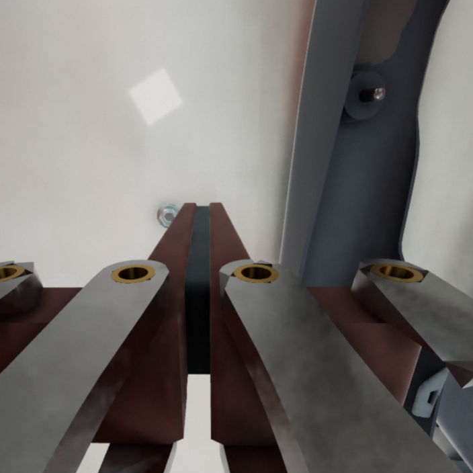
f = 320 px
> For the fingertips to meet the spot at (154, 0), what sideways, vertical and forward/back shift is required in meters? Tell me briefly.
Roughly 0.024 m left, 0.086 m up and 0.076 m forward.
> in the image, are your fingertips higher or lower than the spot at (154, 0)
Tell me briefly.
The fingertips are lower in the image.
